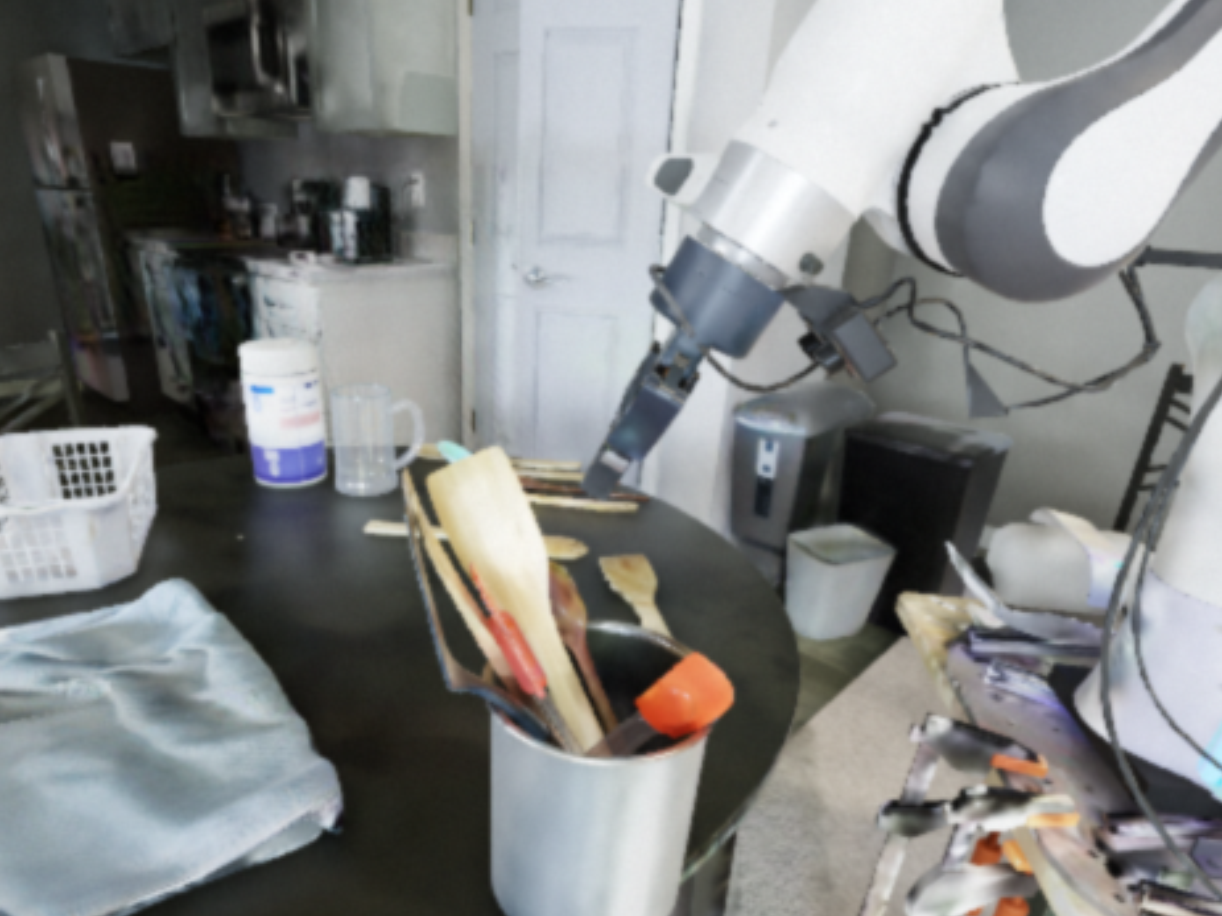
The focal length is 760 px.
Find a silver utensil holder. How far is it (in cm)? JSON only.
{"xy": [595, 859], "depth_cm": 43.2}
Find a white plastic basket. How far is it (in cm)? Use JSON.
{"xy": [30, 539], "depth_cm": 96.3}
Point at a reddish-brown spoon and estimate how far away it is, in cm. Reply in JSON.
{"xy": [563, 611], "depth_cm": 51.7}
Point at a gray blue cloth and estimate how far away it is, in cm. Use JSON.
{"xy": [32, 811], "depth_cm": 53.5}
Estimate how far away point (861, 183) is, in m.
0.423
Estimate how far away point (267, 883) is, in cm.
50.8
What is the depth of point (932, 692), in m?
2.014
